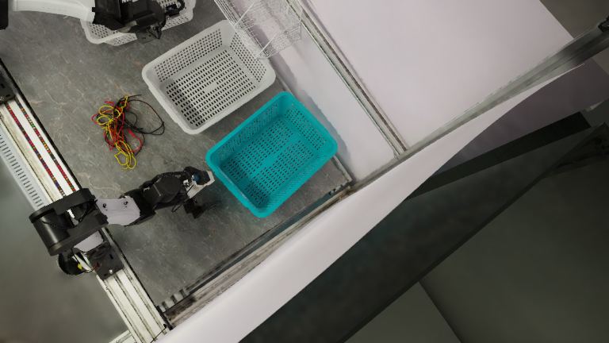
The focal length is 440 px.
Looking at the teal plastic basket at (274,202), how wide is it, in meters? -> 0.4
